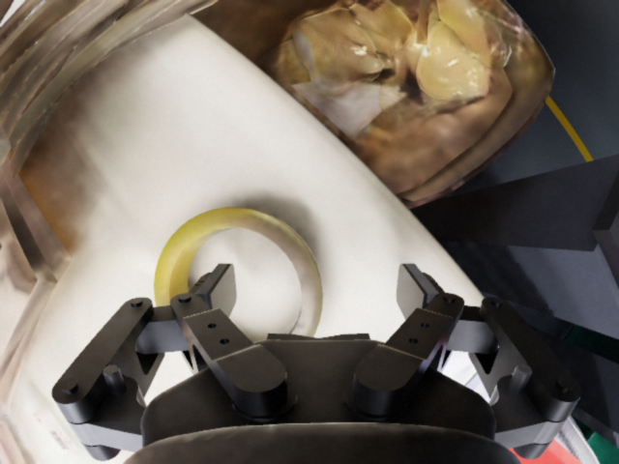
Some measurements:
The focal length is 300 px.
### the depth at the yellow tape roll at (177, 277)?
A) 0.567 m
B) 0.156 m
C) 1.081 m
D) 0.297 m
B)

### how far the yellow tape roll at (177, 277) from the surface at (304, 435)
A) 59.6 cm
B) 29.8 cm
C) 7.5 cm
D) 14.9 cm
D)

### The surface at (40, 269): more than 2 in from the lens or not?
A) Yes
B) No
A)

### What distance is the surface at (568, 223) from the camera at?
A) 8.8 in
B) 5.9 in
A)

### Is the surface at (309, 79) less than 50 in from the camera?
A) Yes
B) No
A)

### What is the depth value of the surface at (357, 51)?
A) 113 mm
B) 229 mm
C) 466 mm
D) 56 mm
C)

